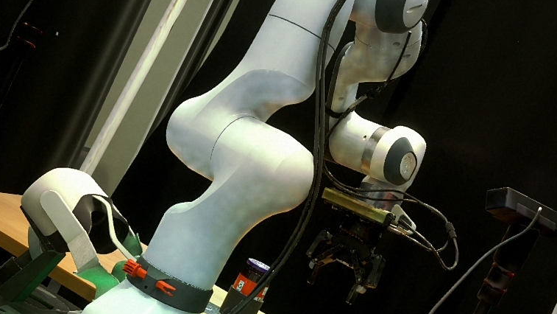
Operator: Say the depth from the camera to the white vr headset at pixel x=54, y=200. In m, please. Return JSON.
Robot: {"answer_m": 1.30}
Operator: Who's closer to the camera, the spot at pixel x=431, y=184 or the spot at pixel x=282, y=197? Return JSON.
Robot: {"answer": "spot at pixel x=282, y=197"}
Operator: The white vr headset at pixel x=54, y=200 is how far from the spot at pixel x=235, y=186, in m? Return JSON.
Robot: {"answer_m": 0.29}
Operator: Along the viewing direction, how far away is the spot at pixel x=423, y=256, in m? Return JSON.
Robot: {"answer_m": 2.35}
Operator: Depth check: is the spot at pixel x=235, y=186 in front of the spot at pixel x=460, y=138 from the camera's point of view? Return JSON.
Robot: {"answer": true}
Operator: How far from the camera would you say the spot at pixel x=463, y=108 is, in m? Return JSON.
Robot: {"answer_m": 2.36}
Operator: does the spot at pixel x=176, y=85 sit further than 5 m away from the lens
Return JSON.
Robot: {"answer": false}
